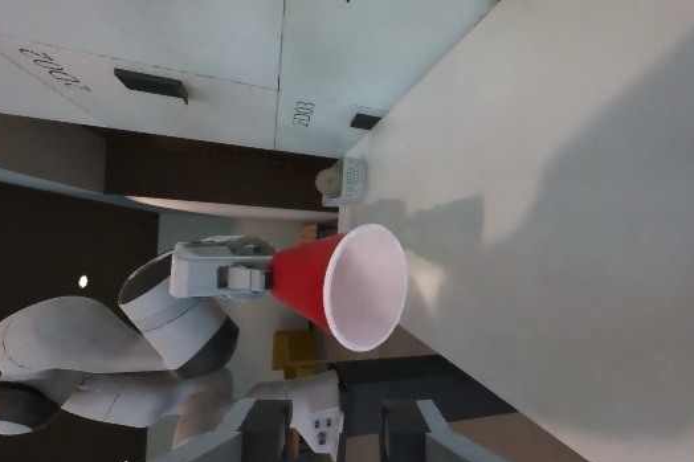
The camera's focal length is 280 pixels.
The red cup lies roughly 0.189 m from the fingertips.
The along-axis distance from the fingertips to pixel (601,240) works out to 0.103 m.
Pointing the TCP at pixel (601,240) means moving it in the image up.
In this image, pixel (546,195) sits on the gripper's right.
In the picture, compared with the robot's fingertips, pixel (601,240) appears higher.
